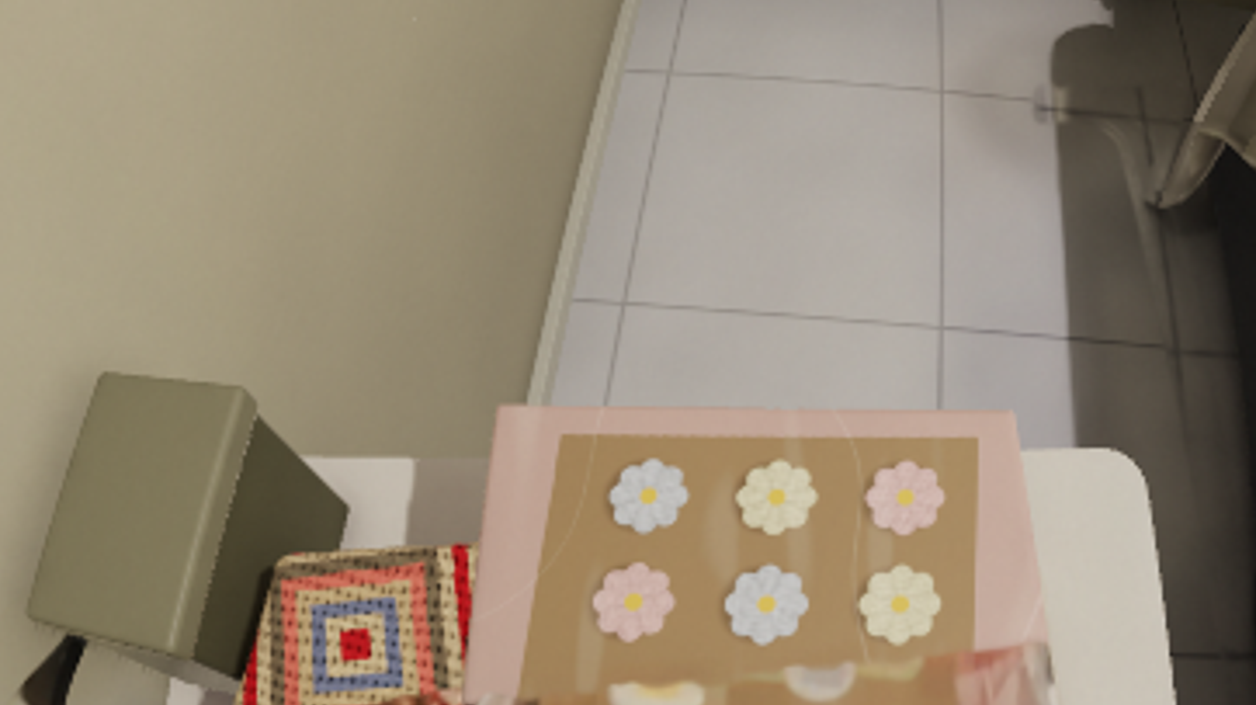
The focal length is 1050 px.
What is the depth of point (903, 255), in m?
1.57
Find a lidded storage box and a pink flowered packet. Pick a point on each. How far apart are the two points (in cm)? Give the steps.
Lidded storage box: pixel (130, 456), depth ≈ 44.7 cm
Pink flowered packet: pixel (799, 616), depth ≈ 44.4 cm
Offset across the image ≈ 33.3 cm
Depth offset = 44.7 - 44.4 = 0.3 cm
Straight-line distance = sqrt(offset across the image^2 + depth offset^2) = sqrt(33.3^2 + 0.3^2) = 33.3 cm
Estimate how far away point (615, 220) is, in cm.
160.3
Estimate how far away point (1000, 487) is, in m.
0.47
